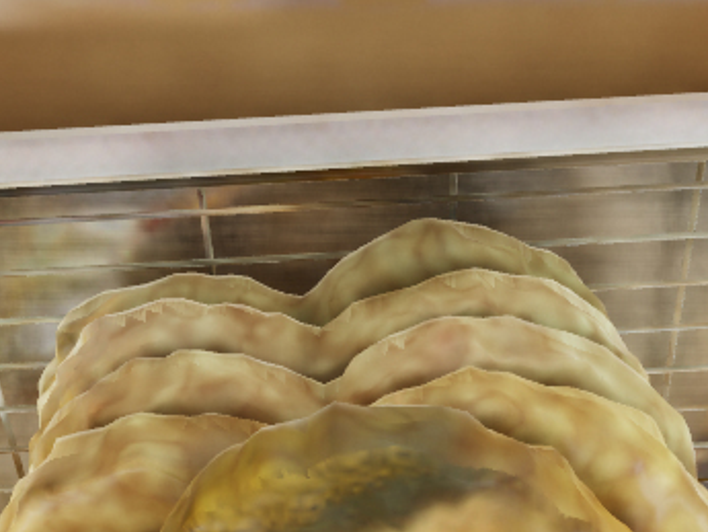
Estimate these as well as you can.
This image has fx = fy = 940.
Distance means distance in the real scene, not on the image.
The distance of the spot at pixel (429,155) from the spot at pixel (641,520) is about 6.9 centimetres.
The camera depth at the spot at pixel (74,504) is 14.7 centimetres.
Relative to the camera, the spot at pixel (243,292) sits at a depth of 18.7 centimetres.
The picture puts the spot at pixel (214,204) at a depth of 20.4 centimetres.
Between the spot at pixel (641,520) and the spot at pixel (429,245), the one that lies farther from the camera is the spot at pixel (429,245).
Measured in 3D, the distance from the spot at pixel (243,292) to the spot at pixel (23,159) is 5.1 centimetres.
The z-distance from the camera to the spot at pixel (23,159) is 15.6 centimetres.
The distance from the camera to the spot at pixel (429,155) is 16.0 centimetres.
